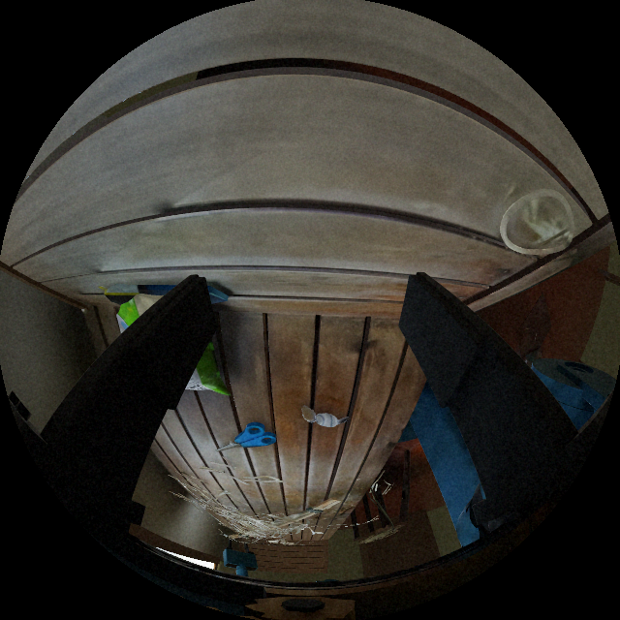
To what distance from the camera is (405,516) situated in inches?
31.31

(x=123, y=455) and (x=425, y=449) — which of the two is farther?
(x=425, y=449)

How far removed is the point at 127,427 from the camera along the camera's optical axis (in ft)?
0.099

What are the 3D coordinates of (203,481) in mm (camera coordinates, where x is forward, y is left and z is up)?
(421, 297, -482)

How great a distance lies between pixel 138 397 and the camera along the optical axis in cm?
3.6

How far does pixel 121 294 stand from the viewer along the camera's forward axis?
0.168 metres

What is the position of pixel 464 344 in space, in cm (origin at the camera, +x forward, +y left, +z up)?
(4.0, -3.5, -0.8)

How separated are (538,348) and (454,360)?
1.891 m

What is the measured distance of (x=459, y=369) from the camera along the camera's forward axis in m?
0.041

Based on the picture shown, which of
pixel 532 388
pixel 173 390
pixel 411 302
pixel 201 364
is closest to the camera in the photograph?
pixel 532 388

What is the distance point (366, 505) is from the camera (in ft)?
3.851

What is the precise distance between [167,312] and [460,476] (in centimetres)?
54.6

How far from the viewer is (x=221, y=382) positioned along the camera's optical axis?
0.822 feet

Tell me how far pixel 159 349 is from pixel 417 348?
0.247 ft

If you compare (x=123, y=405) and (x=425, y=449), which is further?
(x=425, y=449)

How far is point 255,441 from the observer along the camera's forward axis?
1.072ft
